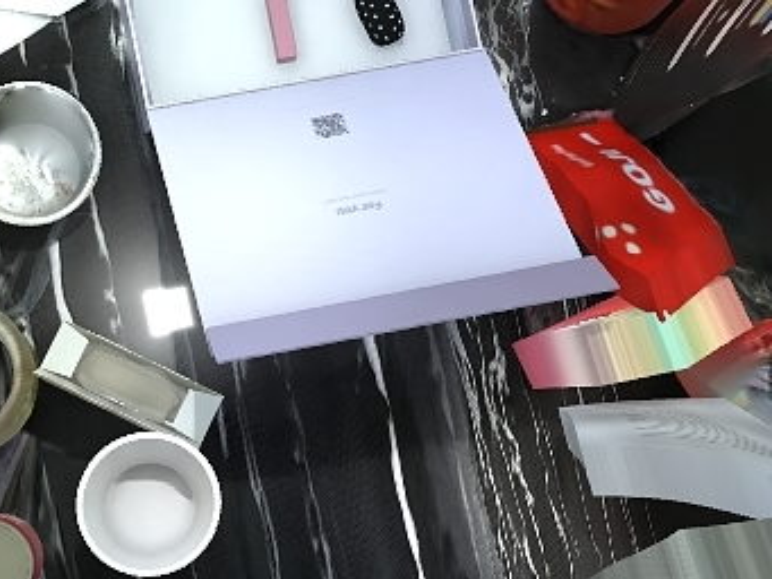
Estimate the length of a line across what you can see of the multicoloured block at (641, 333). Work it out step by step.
Actual size ~ 15.0 cm
Endpoints: (518, 358), (747, 312)
Size in pixels = sqrt((747 - 518)**2 + (358 - 312)**2) = 234 px
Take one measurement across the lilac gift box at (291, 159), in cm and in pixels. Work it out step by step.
Actual size ~ 22.5 cm
Endpoints: (165, 183), (516, 117)
Size in pixels = sqrt((516 - 165)**2 + (183 - 117)**2) = 357 px
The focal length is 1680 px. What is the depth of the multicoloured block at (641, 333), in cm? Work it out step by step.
Distance from the camera = focal length * actual size / size in pixels = 1680 * 15.0 / 234 = 107.7 cm
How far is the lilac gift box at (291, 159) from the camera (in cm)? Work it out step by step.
Distance from the camera = focal length * actual size / size in pixels = 1680 * 22.5 / 357 = 105.9 cm
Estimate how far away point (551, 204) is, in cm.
100.1
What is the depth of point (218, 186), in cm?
103.5
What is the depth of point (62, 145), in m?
1.132
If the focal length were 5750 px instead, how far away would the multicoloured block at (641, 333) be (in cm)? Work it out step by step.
Distance from the camera = focal length * actual size / size in pixels = 5750 * 15.0 / 234 = 368.6 cm
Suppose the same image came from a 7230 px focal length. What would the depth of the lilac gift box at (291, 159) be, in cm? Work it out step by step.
Distance from the camera = focal length * actual size / size in pixels = 7230 * 22.5 / 357 = 455.7 cm
